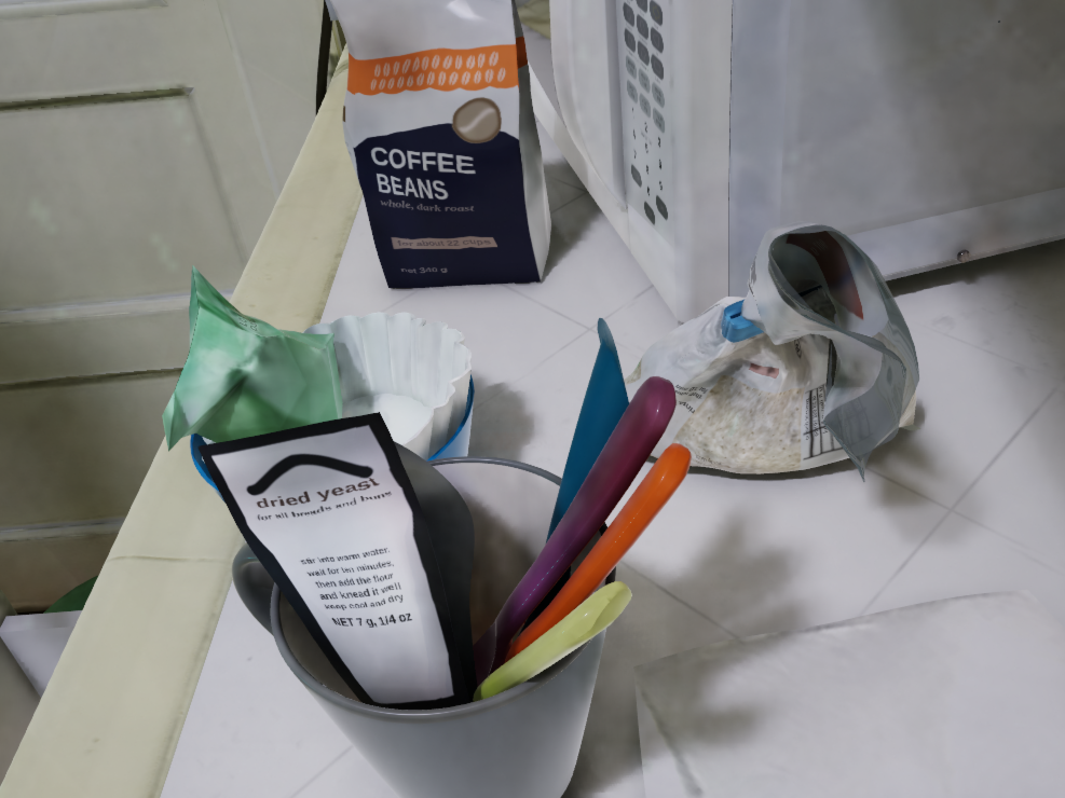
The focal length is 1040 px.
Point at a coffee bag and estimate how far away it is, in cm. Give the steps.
Pixel: (415, 44)
Opposite edges: (344, 134), (531, 102)
Apparent size = sqrt((531 - 344)^2 + (134 - 102)^2) = 190 px
Actual size: about 10.5 cm
Distance = focal length * actual size / apparent size = 1040 * 10.5 / 190 = 57.5 cm
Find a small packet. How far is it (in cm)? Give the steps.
Pixel: (364, 498)
Opposite edges: (291, 605), (456, 490)
Apparent size = sqrt((456 - 291)^2 + (605 - 490)^2) = 201 px
Actual size: about 5.6 cm
Distance = focal length * actual size / apparent size = 1040 * 5.6 / 201 = 29.0 cm
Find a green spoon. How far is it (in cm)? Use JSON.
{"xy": [617, 596], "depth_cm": 24.3}
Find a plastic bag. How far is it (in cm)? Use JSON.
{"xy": [834, 341], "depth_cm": 37.5}
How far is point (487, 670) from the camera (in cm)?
34.3
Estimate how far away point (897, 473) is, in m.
0.465
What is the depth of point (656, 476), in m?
0.268
